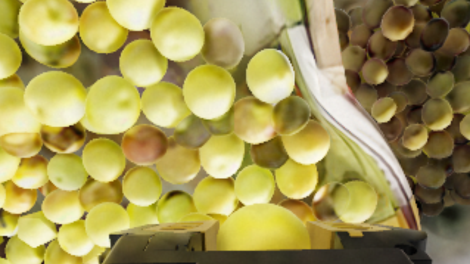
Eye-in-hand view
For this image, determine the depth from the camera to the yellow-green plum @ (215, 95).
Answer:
Approx. 28.5 centimetres
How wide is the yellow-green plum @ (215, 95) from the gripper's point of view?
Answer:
Approx. 3.9 centimetres
